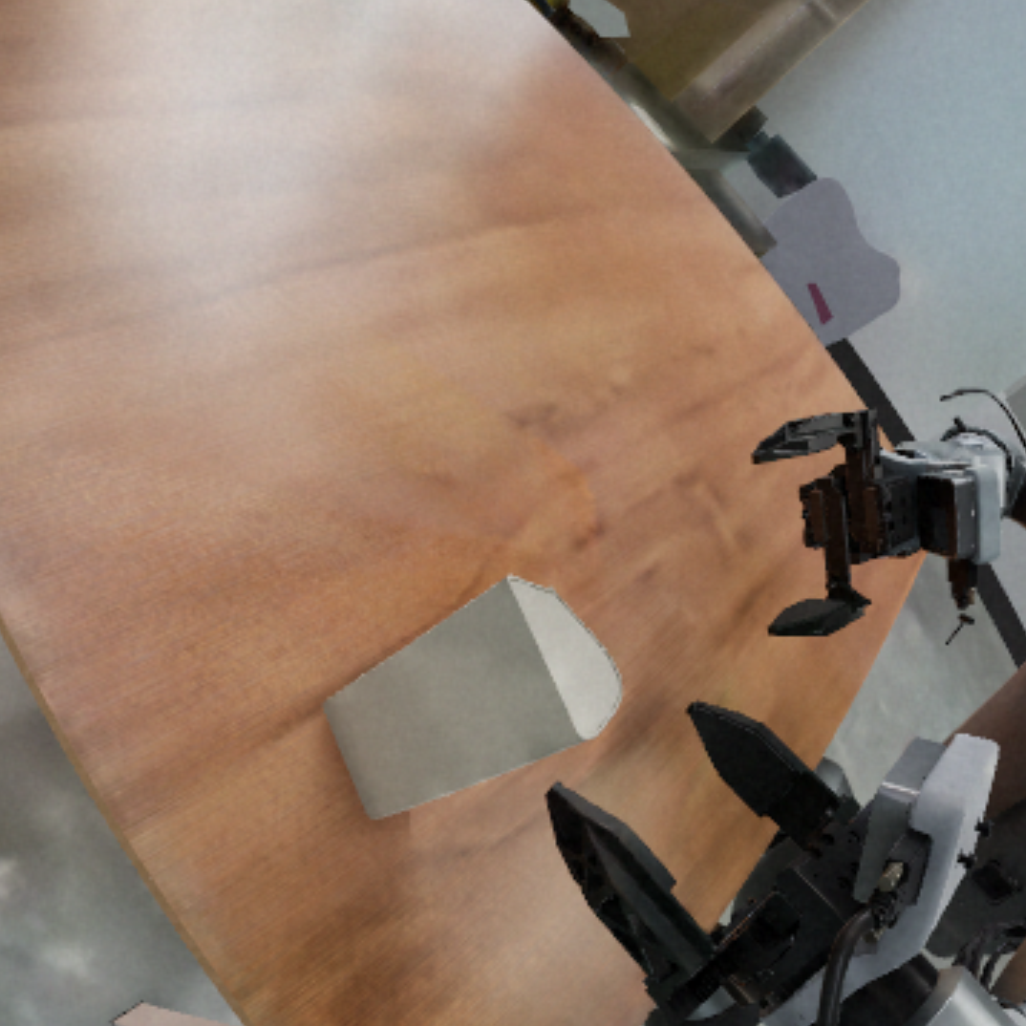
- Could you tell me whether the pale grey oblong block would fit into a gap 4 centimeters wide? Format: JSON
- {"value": false}
